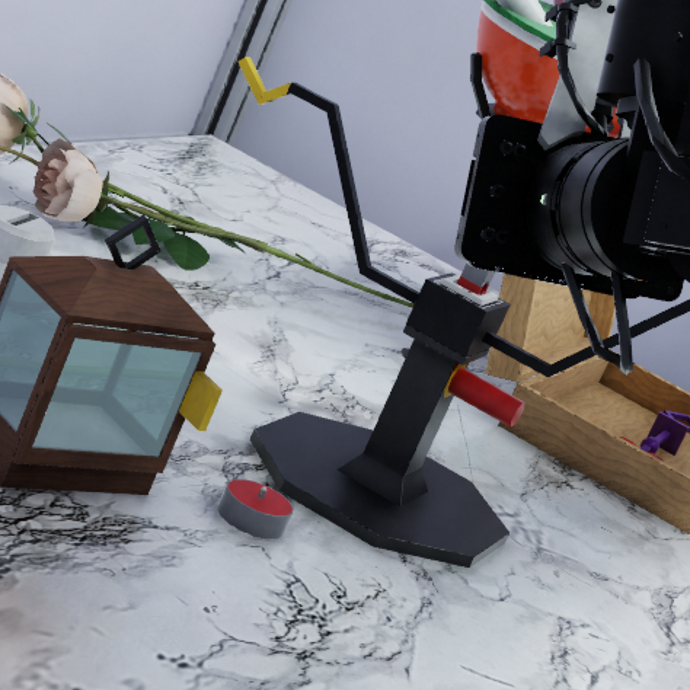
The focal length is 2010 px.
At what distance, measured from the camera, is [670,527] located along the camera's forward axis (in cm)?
132.8

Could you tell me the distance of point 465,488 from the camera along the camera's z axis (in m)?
1.22

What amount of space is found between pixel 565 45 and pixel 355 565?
1.078 feet

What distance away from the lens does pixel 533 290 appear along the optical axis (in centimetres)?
135.4

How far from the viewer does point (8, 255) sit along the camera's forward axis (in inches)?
47.56

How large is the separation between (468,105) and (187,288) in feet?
1.62

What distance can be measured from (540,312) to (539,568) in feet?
1.03

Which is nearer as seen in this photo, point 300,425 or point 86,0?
point 300,425

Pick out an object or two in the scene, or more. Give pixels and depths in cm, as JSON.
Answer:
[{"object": "tea light", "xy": [255, 508], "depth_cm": 104.4}, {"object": "pedestal", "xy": [377, 505], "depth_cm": 113.2}, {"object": "lantern", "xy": [57, 357], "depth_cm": 95.5}, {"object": "black support", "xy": [453, 331], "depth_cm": 112.0}, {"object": "pale roses", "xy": [67, 171], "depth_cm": 134.4}]

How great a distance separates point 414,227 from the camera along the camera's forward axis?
5.984ft

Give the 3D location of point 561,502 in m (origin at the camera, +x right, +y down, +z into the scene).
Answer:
(0.139, 0.101, 1.287)

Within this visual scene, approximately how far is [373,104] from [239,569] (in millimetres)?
890

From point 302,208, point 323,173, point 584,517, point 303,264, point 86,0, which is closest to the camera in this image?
point 584,517

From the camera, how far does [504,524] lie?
1.21 metres

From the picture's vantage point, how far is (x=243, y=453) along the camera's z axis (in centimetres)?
114.7

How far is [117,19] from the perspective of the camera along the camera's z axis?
1.66 meters

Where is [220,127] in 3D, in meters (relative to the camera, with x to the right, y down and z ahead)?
(-0.115, -0.202, 1.858)

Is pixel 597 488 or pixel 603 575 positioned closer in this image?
pixel 603 575
